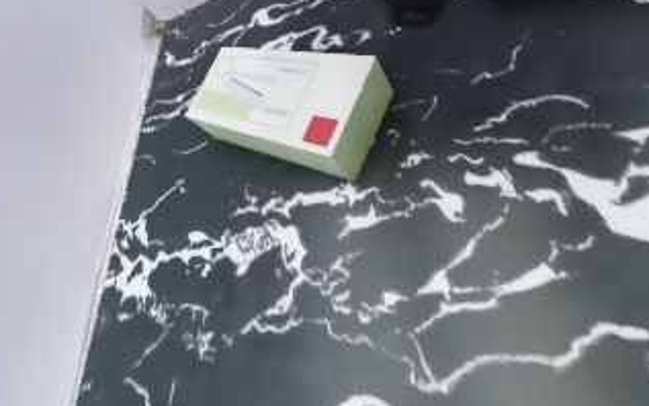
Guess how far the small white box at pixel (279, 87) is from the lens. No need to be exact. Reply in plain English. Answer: The camera sees the small white box at pixel (279, 87) at a depth of 19 cm.
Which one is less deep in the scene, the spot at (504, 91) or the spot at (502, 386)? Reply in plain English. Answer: Comparing how far the spot at (504, 91) and the spot at (502, 386) are from the camera, the nearer is the spot at (502, 386).
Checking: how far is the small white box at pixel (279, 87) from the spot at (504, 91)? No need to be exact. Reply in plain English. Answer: The 3D distance between the small white box at pixel (279, 87) and the spot at (504, 91) comes to 11 cm.
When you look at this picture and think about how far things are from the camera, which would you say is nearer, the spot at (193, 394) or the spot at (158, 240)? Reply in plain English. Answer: Of the spot at (193, 394) and the spot at (158, 240), the one in front from the camera's view is the spot at (193, 394).
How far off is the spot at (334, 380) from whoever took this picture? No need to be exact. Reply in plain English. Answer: The range from the camera to the spot at (334, 380) is 17 cm.
